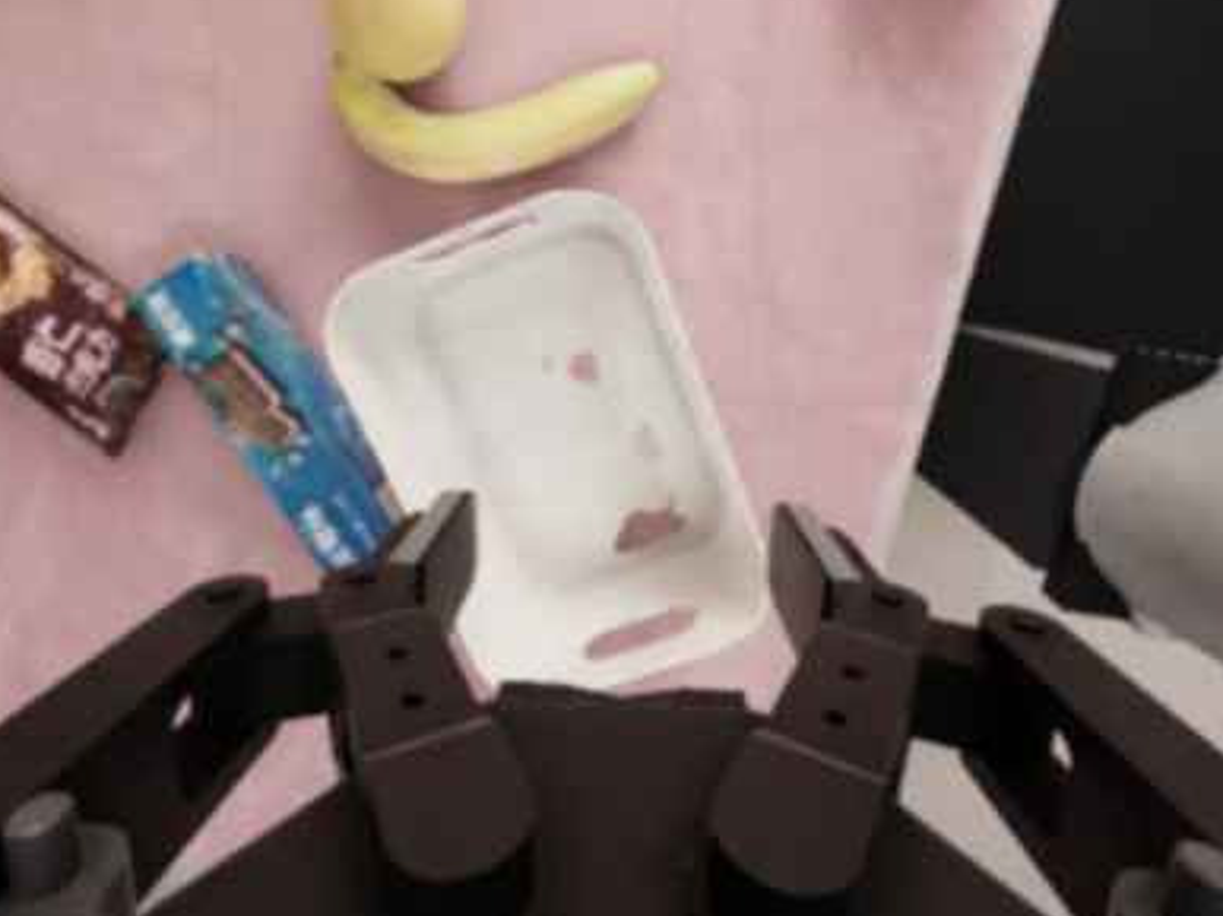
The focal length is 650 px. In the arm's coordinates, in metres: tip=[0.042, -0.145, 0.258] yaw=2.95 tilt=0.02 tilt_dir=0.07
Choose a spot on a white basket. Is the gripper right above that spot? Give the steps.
White basket: pixel (625, 438)
Spot straight below the gripper: (632, 350)
Gap right in the picture ≈ -0.003 m
Gap up in the picture ≈ -0.059 m
Picture right, in the arm's axes = (cos(yaw), sin(yaw)) = (cos(2.95), sin(2.95)) = (-0.982, 0.190)
Picture up, in the arm's axes = (-sin(yaw), cos(yaw)) = (-0.190, -0.982)
Move = gap right × picture right + gap up × picture up = -0.003 × (-0.982, 0.190) + (-0.059) × (-0.190, -0.982) = (0.014, 0.057) m
New position = tip + move = (0.042, -0.145) + (0.014, 0.057) = (0.056, -0.088) m
Length of the move = √(0.014² + 0.057²) = 0.059 m
Lined up (within 0.02 m)? 0.059 ≥ 0.02, so no
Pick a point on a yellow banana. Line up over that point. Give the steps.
Yellow banana: pixel (518, 137)
Spot straight below the gripper: (632, 350)
Gap right in the picture ≈ -0.068 m
Gap up in the picture ≈ 0.120 m
Picture right, in the arm's axes = (cos(yaw), sin(yaw)) = (cos(2.95), sin(2.95)) = (-0.982, 0.190)
Picture up, in the arm's axes = (-sin(yaw), cos(yaw)) = (-0.190, -0.982)
Move = gap right × picture right + gap up × picture up = -0.068 × (-0.982, 0.190) + 0.120 × (-0.190, -0.982) = (0.044, -0.131) m
New position = tip + move = (0.042, -0.145) + (0.044, -0.131) = (0.086, -0.276) m
Length of the move = √(0.044² + (-0.131)²) = 0.138 m
Already lined up (within 0.02 m)? 0.138 ≥ 0.02, so no
